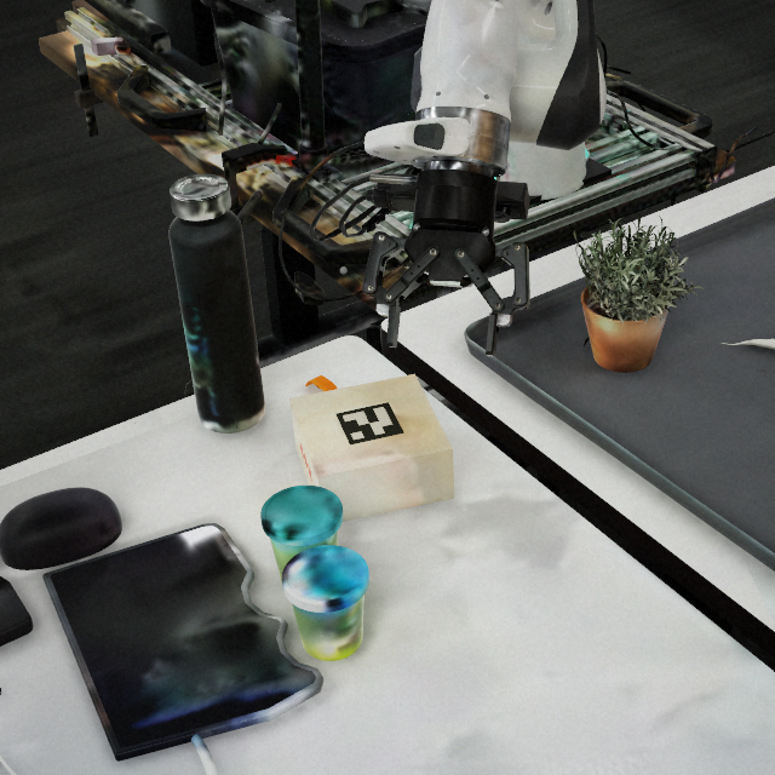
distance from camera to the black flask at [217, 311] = 1.4 metres
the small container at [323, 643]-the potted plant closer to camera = the small container
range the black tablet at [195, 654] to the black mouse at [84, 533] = 0.2 metres
